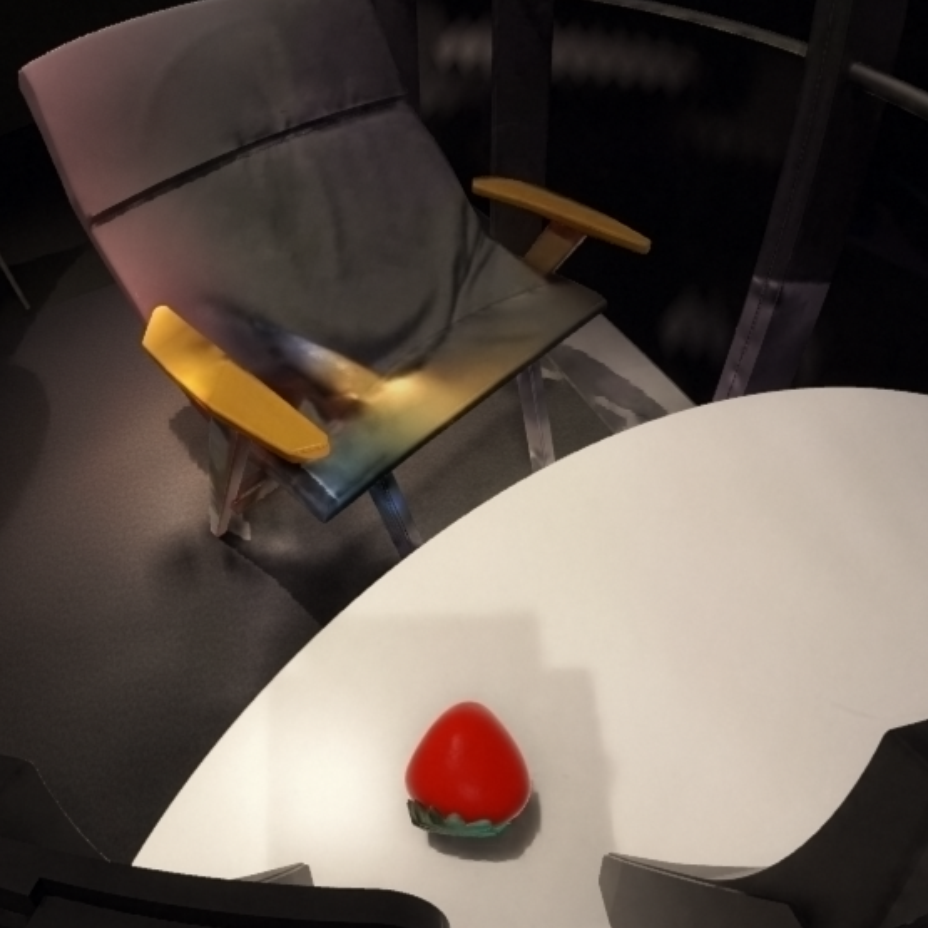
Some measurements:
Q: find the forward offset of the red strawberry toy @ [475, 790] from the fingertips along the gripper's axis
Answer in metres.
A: 0.050
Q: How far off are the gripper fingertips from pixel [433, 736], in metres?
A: 0.068
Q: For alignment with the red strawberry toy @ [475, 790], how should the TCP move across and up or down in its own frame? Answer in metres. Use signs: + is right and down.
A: 0.008, 0.014
